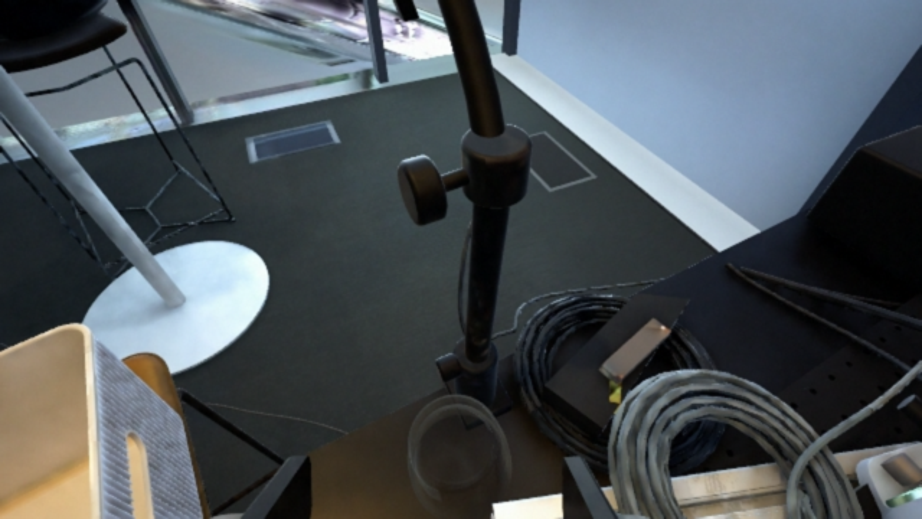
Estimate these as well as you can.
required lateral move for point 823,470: right
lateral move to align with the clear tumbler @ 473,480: 1.5 centimeters right
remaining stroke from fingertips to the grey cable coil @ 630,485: 8.4 centimeters
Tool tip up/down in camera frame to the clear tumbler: down
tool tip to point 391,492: 19.2 centimeters
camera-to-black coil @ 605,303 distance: 40.4 centimeters
